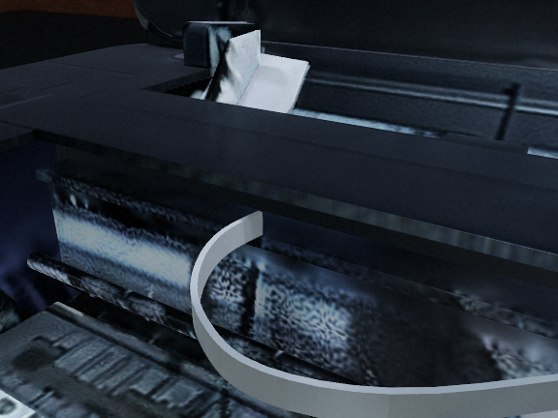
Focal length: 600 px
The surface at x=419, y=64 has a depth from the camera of 0.254 m.
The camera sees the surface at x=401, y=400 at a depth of 0.100 m.
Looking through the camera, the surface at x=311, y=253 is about 0.160 m away.
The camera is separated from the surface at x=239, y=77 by 0.280 m.
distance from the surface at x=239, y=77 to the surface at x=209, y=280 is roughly 0.122 m
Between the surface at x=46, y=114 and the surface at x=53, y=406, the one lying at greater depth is the surface at x=46, y=114.
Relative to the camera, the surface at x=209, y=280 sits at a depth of 0.192 m.
